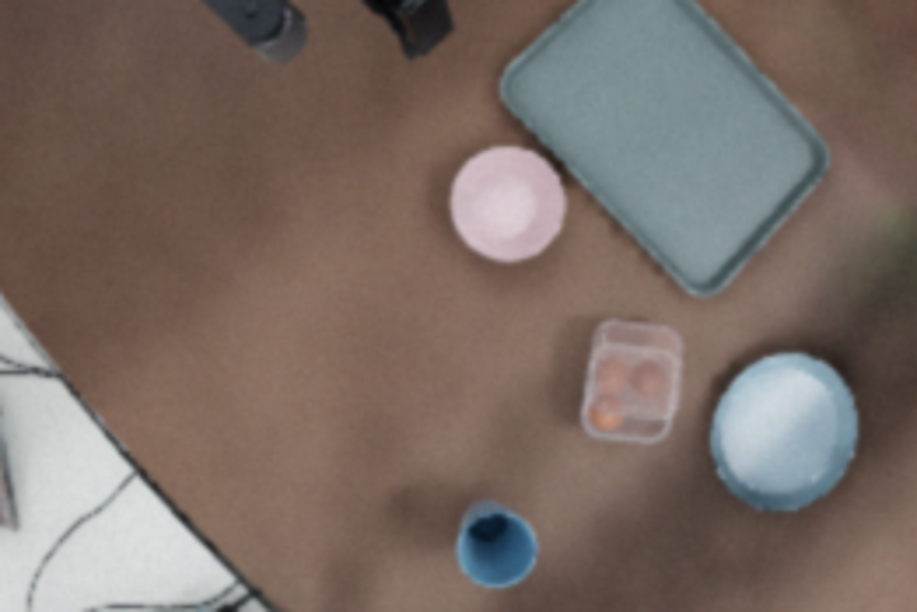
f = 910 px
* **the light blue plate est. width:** 187mm.
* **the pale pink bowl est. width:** 119mm.
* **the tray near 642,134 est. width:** 345mm.
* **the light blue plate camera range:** 1027mm.
